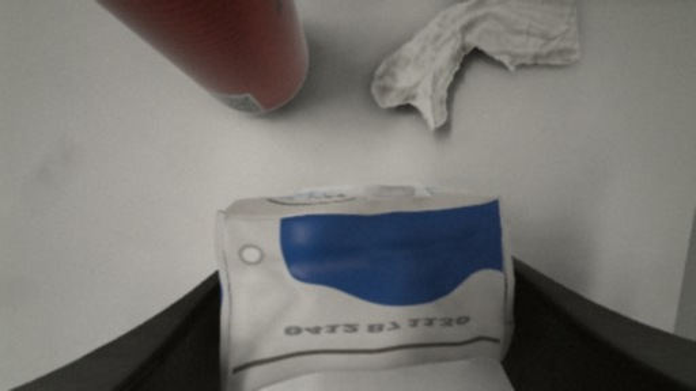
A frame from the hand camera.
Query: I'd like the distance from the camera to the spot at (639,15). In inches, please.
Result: about 7.9 in
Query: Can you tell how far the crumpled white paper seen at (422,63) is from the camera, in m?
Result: about 0.184 m
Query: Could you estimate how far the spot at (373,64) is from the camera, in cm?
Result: about 20.1 cm
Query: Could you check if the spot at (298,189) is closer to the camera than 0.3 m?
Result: yes
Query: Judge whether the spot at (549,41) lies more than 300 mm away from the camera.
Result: no
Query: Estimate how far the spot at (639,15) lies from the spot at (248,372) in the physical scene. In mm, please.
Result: about 255 mm
